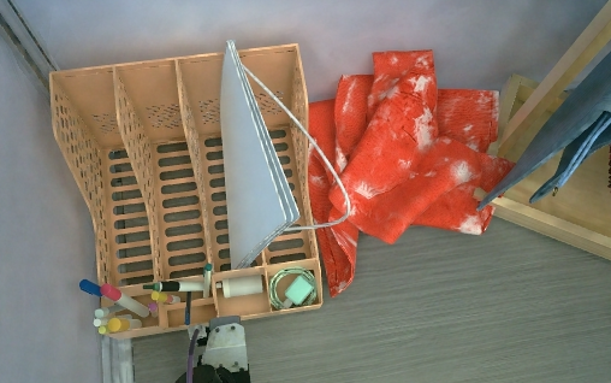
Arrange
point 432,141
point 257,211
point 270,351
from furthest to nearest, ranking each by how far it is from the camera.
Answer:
point 432,141 > point 270,351 > point 257,211

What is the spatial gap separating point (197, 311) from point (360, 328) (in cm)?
25.9

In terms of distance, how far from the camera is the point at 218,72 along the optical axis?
0.91m

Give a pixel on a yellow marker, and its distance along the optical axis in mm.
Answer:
(117, 326), 916 mm

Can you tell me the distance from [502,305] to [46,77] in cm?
76.8

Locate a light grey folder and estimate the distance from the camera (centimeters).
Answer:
(253, 188), 84.2 centimeters

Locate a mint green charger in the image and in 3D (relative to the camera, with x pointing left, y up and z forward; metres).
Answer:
(297, 284), at (0.012, -0.145, 1.011)

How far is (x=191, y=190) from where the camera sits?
1.08m

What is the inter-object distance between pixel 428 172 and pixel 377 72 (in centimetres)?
17.9

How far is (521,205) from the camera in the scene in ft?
3.46

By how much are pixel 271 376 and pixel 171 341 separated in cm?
16.4

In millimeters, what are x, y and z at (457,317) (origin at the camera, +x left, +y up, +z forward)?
(-245, -203, 1050)

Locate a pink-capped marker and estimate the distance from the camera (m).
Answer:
[113, 296], 0.929 m

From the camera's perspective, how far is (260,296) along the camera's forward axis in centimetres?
102.0

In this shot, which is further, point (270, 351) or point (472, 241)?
point (472, 241)

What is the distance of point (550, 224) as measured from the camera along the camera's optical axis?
1050 millimetres

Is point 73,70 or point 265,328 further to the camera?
point 265,328

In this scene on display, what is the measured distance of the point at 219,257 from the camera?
1.06 metres

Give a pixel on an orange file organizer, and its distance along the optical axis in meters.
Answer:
(120, 90), 0.870 meters

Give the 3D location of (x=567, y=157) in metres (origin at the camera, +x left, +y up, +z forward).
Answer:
(-0.407, 0.053, 1.014)

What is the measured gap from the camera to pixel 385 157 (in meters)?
1.05

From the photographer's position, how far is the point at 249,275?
1.01 meters
